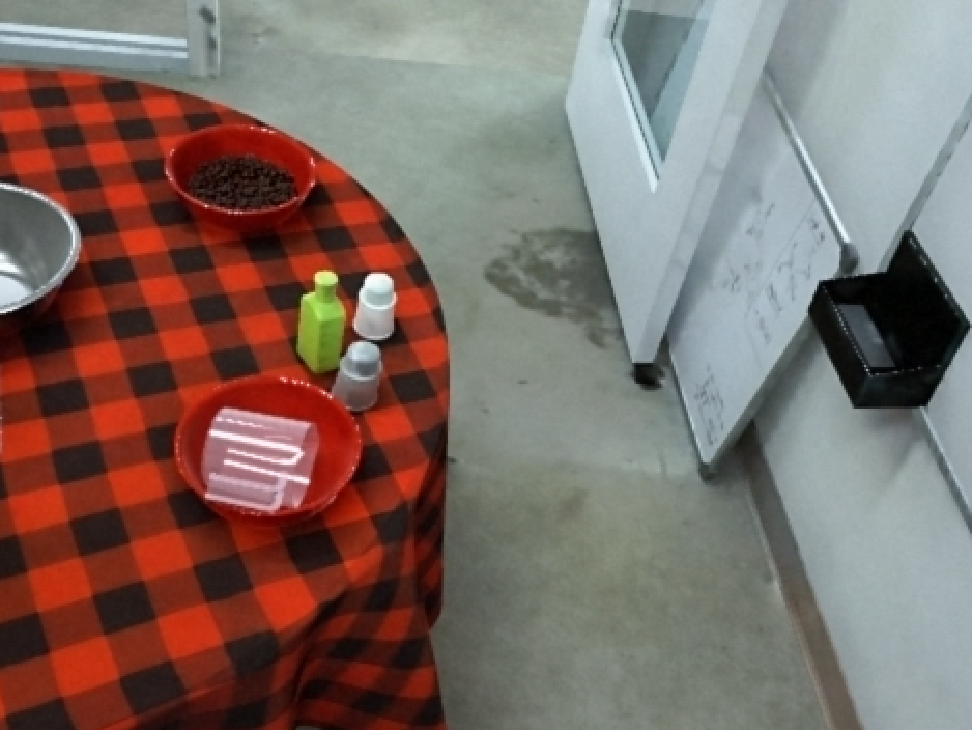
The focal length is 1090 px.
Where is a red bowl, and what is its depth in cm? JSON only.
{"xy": [264, 137], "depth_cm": 130.6}
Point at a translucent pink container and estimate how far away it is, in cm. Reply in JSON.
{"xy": [235, 459], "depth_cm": 96.3}
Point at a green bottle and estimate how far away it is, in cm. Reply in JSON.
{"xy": [316, 341], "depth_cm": 110.3}
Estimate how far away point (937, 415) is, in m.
1.521
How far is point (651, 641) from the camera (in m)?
1.854
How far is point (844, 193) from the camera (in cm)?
180.7
